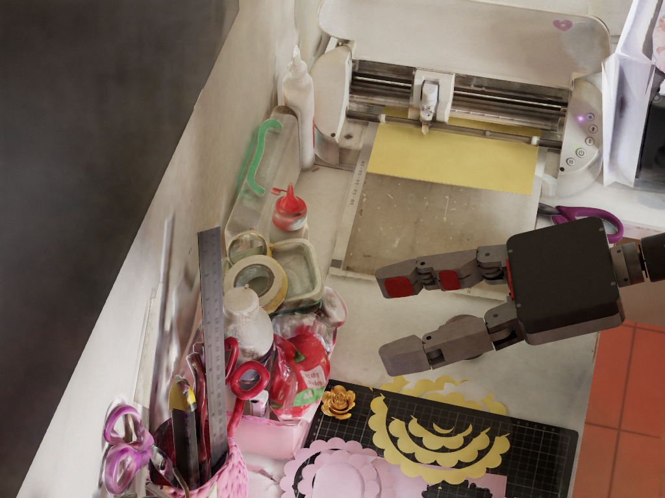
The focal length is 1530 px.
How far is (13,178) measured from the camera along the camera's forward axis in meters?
1.141

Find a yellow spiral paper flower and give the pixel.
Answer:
[430, 474]

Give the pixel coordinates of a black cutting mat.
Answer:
(550, 447)

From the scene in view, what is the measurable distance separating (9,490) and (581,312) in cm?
67.8

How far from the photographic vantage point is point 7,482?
1.248m

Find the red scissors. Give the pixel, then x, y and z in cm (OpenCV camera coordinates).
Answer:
[241, 369], at (-9.8, 13.2, 166.4)

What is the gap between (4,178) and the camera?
112.3 centimetres

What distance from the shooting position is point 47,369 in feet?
4.247

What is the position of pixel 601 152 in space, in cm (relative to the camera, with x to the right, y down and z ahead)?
(35.8, -12.8, 203.8)

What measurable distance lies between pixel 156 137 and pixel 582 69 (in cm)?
74.1

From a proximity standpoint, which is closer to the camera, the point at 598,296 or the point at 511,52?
the point at 598,296

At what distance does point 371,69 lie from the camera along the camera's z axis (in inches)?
84.57

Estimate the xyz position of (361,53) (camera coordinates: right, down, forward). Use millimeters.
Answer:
(39, -263, 2056)

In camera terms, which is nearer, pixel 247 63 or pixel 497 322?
pixel 497 322

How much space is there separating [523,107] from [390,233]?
275 millimetres

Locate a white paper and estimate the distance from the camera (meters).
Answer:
(628,108), 1.983 meters

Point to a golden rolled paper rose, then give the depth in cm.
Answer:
(341, 399), 179.8 cm

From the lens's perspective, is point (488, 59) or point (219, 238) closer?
point (219, 238)

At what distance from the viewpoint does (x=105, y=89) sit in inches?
51.45

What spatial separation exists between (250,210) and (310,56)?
402mm

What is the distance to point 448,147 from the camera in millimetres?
2069

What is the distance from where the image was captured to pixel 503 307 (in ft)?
5.547
